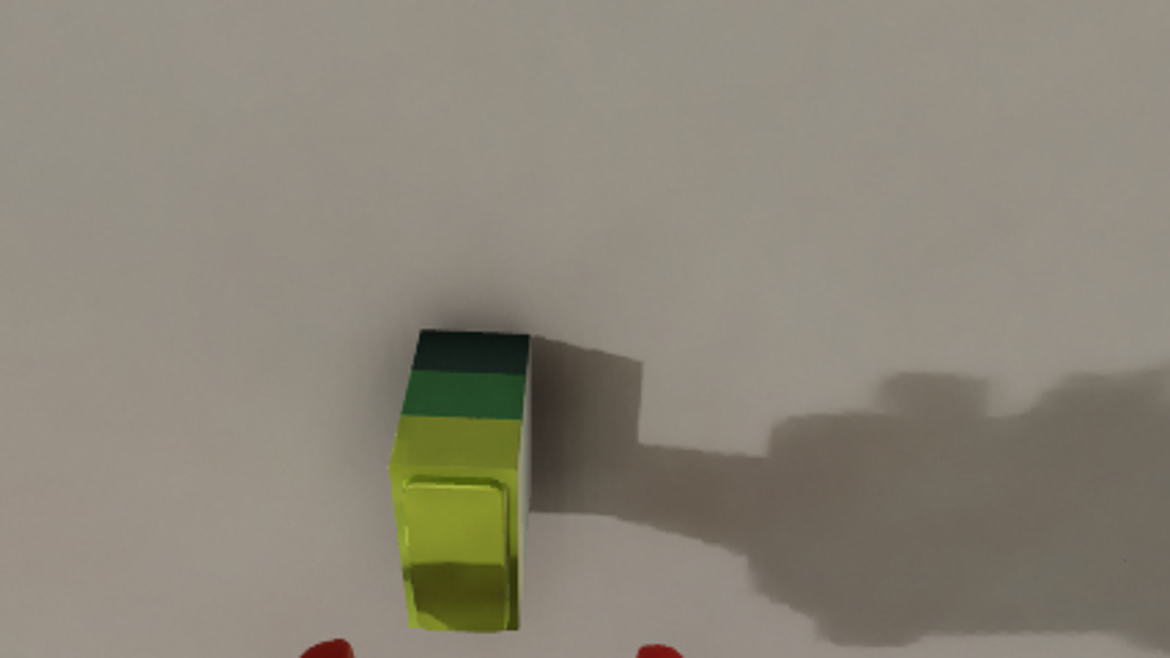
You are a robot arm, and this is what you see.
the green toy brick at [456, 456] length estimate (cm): 4.2
